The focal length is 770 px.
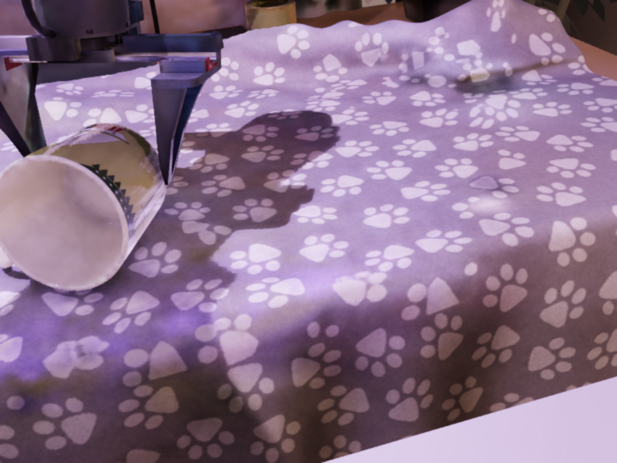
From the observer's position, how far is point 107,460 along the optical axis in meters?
0.472

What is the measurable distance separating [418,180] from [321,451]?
211 millimetres

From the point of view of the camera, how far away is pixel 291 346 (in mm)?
480

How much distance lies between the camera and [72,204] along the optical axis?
541 millimetres

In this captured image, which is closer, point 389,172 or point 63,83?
point 389,172

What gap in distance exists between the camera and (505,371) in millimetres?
550

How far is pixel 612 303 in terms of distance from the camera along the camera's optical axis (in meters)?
0.544

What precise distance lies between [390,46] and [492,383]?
41.6 centimetres

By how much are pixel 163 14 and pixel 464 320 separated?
2.182ft

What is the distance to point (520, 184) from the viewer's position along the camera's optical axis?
0.567 m

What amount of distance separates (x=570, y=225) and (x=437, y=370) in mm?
132

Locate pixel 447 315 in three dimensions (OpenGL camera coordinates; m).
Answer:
(0.091, -0.055, -0.508)

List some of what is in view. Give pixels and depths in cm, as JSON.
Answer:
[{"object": "coffee cup", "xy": [59, 189], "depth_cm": 53.3}]

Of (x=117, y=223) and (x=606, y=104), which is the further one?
(x=606, y=104)

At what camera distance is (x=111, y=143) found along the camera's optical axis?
485 mm

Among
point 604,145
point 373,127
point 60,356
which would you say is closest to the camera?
point 60,356

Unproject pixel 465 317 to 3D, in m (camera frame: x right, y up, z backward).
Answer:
(0.105, -0.058, -0.515)

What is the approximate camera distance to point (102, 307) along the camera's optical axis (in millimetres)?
473
